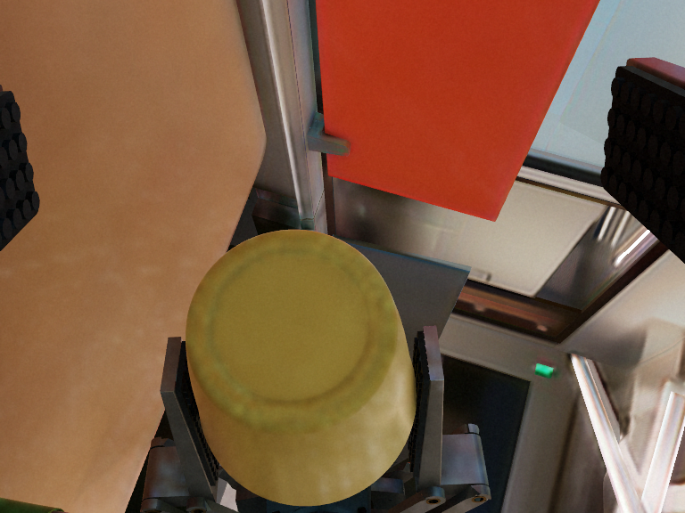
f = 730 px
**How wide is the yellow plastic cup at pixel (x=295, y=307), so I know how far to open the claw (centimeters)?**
5.5

